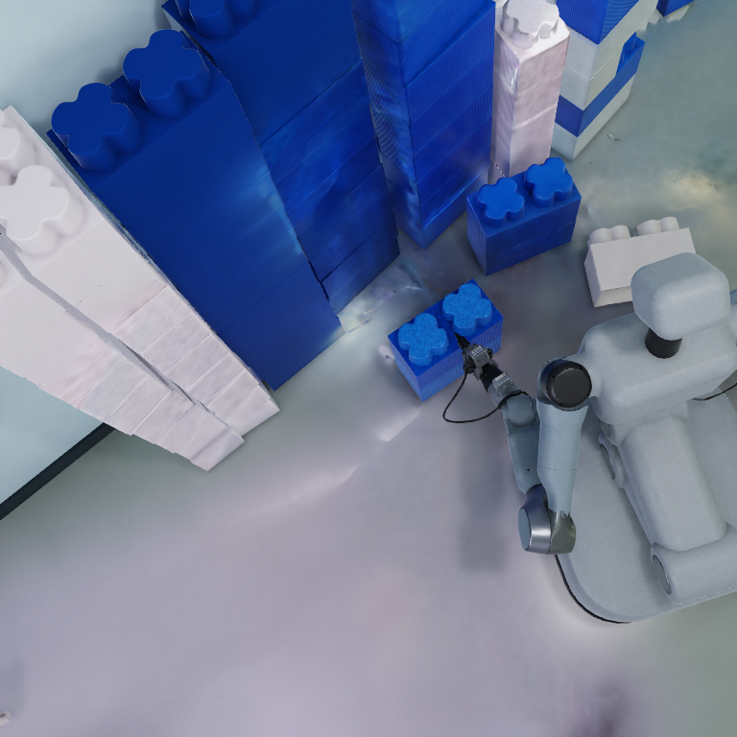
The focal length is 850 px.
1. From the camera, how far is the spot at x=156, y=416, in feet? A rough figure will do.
7 ft
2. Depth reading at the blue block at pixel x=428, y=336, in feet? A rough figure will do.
8 ft
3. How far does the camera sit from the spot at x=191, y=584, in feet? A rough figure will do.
8 ft
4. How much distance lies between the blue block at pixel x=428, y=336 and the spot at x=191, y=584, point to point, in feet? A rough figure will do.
3 ft
